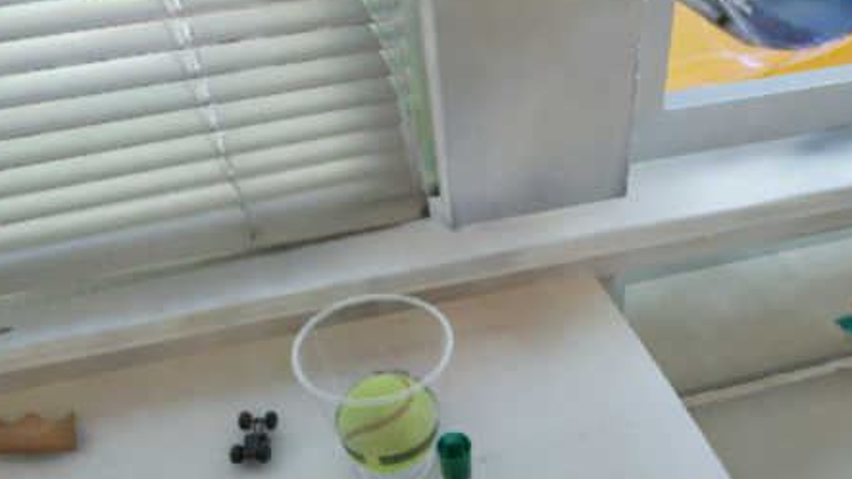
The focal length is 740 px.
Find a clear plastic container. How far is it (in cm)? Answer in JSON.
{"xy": [370, 349], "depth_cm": 49.5}
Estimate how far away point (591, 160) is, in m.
0.591
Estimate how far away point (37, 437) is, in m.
0.519
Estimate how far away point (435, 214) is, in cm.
61.3
